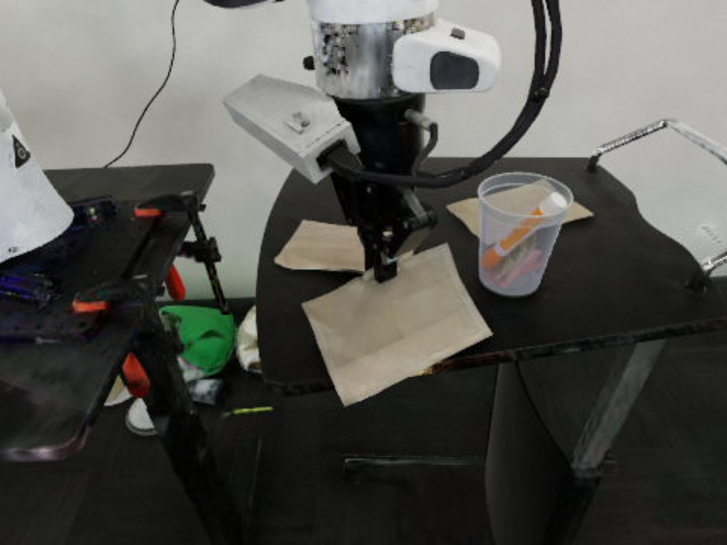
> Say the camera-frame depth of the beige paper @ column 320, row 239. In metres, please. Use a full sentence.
Looking through the camera, the beige paper @ column 320, row 239 is about 0.7 m away.
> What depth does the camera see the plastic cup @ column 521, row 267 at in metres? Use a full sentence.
From the lens, the plastic cup @ column 521, row 267 is about 0.5 m away.
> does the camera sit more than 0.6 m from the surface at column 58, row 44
yes
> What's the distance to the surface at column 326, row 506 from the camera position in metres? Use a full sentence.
The surface at column 326, row 506 sits 1.4 m from the camera.
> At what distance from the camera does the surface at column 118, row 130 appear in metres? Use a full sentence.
The depth of the surface at column 118, row 130 is 1.5 m.
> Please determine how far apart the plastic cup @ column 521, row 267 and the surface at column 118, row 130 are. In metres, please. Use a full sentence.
The actual distance between the plastic cup @ column 521, row 267 and the surface at column 118, row 130 is close to 1.4 m.
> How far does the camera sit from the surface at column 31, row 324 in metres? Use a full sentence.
The camera's distance to the surface at column 31, row 324 comes out to 0.6 m.
